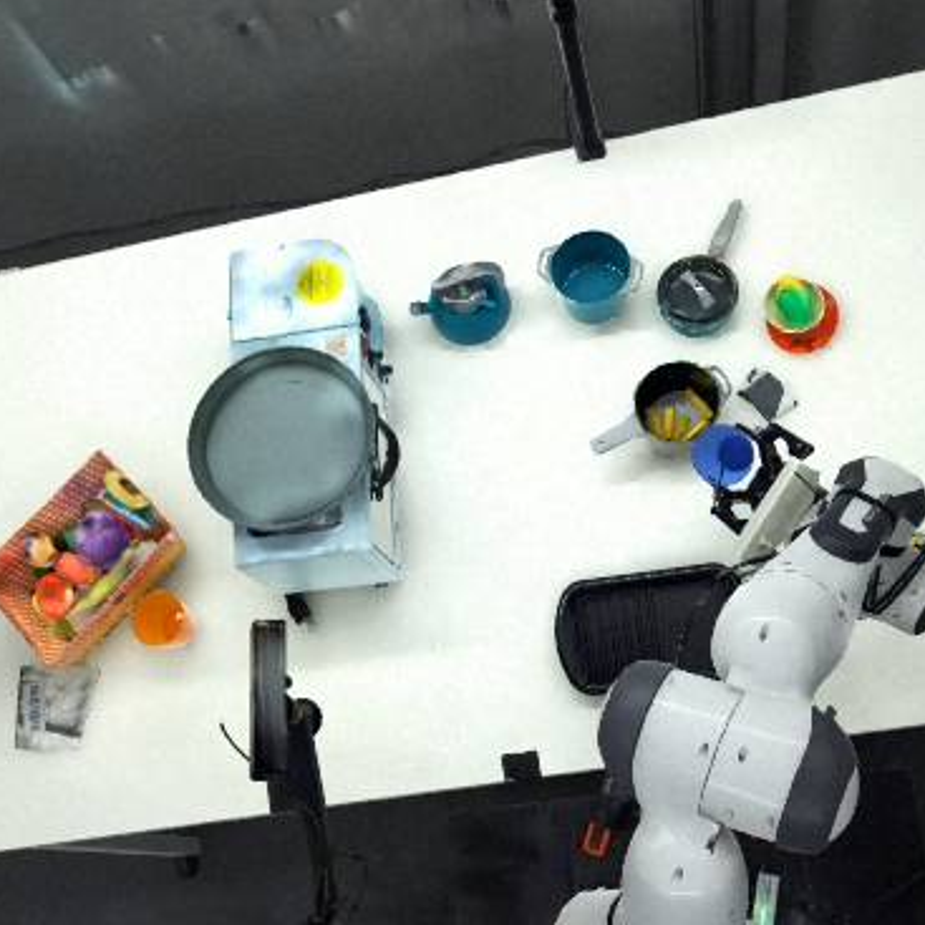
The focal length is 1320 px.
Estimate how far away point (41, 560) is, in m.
1.87
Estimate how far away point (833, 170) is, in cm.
190.7
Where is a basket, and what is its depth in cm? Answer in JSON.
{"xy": [16, 591], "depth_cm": 194.3}
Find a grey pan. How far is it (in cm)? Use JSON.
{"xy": [321, 419], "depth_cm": 172.6}
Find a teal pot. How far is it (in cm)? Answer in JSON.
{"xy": [596, 291], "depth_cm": 192.5}
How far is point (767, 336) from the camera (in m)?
1.85
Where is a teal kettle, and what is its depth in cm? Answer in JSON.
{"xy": [482, 318], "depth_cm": 188.9}
